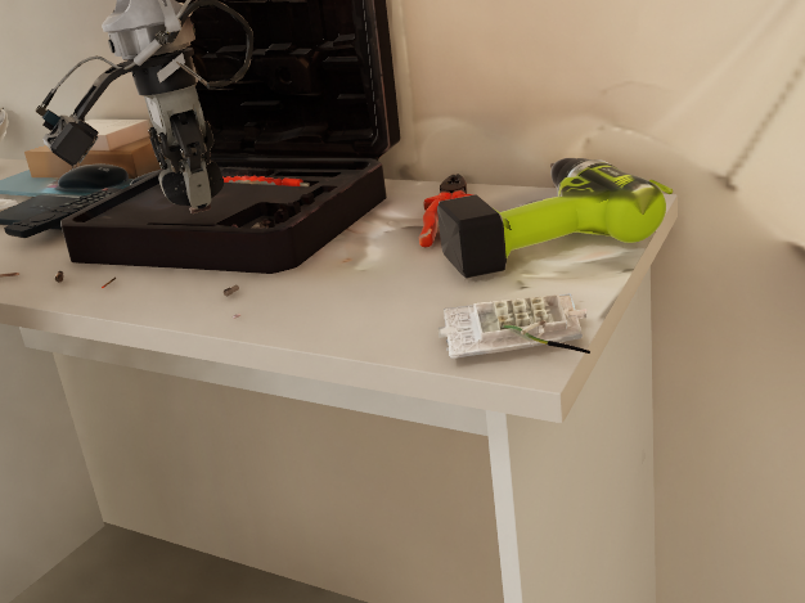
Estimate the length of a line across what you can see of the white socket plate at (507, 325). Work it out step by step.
Actual size: about 11.3 cm
Edge pixels: (438, 328), (578, 323)
Size in pixels = sqrt((578 - 438)^2 + (328 - 323)^2) = 140 px
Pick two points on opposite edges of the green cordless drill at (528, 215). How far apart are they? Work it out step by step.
Actual size: about 23.2 cm
Edge pixels: (440, 235), (665, 186)
Size in pixels = sqrt((665 - 440)^2 + (235 - 186)^2) = 230 px
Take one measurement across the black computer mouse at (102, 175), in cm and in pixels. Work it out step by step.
Actual size: about 10.1 cm
Edge pixels: (58, 180), (128, 173)
Size in pixels = sqrt((128 - 58)^2 + (180 - 173)^2) = 70 px
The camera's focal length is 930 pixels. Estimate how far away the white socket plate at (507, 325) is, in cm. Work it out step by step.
Distance from the camera = focal length * actual size / size in pixels = 930 * 11.3 / 140 = 75.1 cm
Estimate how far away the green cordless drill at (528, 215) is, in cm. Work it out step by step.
Distance from the camera = focal length * actual size / size in pixels = 930 * 23.2 / 230 = 93.8 cm
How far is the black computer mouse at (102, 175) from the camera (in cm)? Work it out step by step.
Distance from the camera = focal length * actual size / size in pixels = 930 * 10.1 / 70 = 134.2 cm
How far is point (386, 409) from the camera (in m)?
1.30
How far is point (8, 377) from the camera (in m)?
1.63
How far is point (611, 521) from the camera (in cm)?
104.1
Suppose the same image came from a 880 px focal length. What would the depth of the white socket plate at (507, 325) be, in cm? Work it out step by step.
Distance from the camera = focal length * actual size / size in pixels = 880 * 11.3 / 140 = 71.0 cm
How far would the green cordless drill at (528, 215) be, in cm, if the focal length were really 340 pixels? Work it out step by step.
Distance from the camera = focal length * actual size / size in pixels = 340 * 23.2 / 230 = 34.3 cm
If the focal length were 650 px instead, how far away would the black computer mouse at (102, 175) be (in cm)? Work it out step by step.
Distance from the camera = focal length * actual size / size in pixels = 650 * 10.1 / 70 = 93.8 cm
